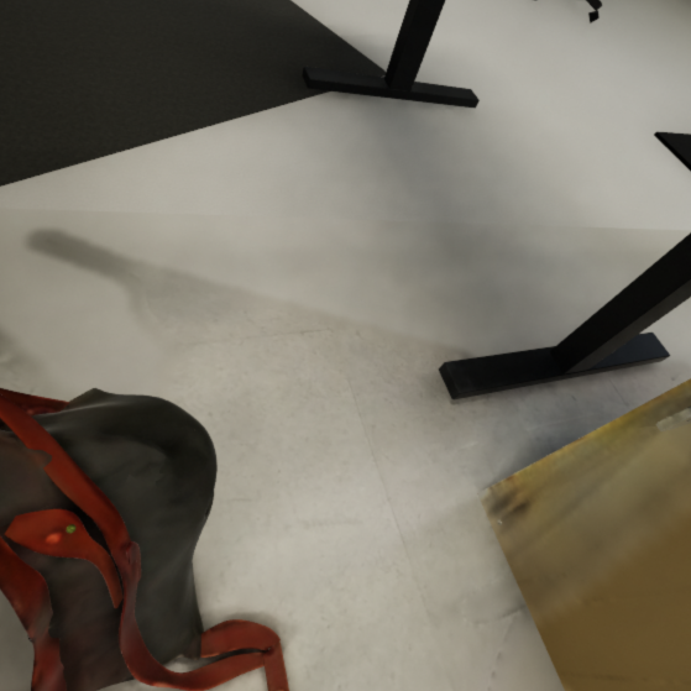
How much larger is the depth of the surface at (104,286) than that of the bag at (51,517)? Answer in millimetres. 487 mm
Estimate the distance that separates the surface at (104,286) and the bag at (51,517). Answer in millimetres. 578 mm
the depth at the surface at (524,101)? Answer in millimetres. 1688 mm
